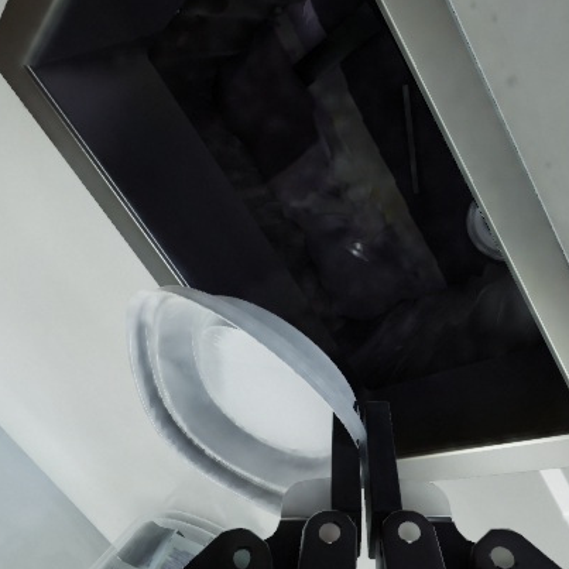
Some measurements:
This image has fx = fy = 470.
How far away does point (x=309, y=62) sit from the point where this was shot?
21.8 in

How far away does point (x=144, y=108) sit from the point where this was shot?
11.3 in

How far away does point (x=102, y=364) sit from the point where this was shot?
13.4 in

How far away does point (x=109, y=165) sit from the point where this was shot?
10.0 in

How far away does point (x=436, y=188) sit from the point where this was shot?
21.2 in

